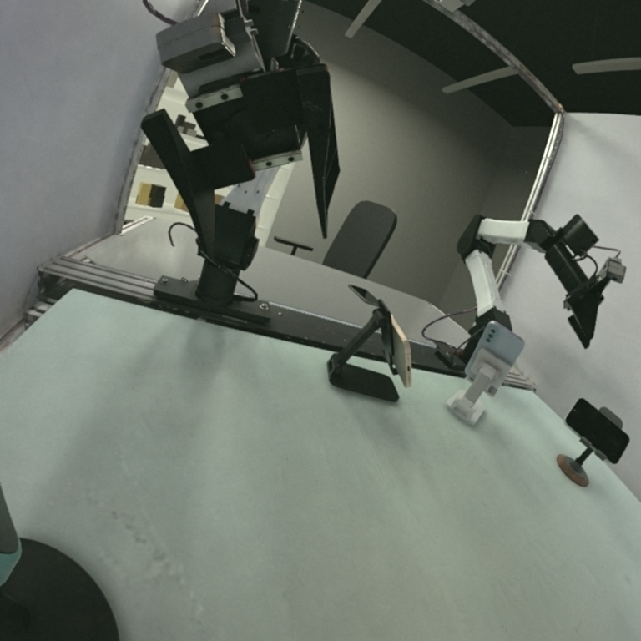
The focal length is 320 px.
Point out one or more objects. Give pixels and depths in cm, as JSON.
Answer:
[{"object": "gold edged phone", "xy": [405, 369], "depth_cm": 37.8}, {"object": "black folding phone stand", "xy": [339, 377], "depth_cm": 44.6}, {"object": "white phone stand", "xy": [488, 363], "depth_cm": 48.1}]

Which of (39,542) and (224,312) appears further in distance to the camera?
(224,312)

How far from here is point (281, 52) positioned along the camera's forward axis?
0.208 m

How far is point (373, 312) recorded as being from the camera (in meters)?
0.446

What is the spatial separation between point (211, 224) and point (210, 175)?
0.048 meters

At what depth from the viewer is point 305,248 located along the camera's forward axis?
6.584 feet

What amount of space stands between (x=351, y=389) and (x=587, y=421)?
46.0 cm

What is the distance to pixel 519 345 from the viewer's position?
41.9cm

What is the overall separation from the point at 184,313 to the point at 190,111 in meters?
0.327

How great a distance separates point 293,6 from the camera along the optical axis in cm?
16.5

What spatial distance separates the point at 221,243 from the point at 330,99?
29.2cm

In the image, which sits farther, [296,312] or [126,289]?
[296,312]

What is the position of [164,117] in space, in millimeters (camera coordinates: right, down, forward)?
(-108, -141, 169)

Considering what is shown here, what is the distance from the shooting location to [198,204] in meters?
0.217

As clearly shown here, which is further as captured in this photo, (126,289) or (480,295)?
(480,295)

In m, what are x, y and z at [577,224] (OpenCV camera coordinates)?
(0.512, -0.192, 0.461)

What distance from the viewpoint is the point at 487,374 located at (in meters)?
0.472

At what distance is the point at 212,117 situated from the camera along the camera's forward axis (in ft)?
0.677
